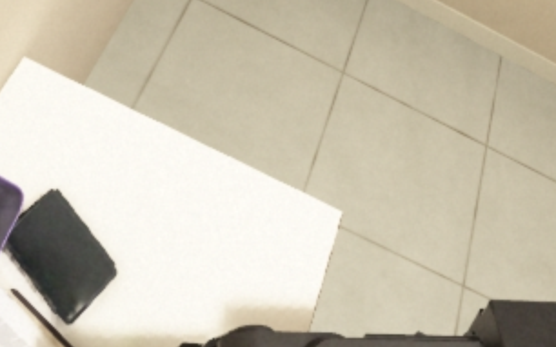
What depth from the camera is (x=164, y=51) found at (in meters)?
2.122

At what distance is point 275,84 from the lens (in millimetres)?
2204

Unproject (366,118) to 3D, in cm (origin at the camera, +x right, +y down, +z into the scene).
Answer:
(23.3, -14.5, 226.4)

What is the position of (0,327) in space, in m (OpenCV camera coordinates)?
(-0.285, 0.158, 0.909)

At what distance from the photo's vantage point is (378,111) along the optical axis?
7.522 ft

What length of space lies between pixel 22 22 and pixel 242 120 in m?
1.141

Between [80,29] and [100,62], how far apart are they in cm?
55.2

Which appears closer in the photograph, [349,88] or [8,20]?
[8,20]

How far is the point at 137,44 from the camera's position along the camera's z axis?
2102 millimetres

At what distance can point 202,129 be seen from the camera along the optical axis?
2.055 meters

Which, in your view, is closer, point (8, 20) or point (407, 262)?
point (8, 20)

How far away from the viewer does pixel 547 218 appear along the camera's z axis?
2.335 m

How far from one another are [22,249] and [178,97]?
114.1cm

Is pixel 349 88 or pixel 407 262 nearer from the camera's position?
pixel 407 262

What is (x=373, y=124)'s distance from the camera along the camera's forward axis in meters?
2.264

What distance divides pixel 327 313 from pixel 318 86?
24.54 inches

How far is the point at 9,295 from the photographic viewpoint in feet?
3.050

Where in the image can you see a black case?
(69, 267)
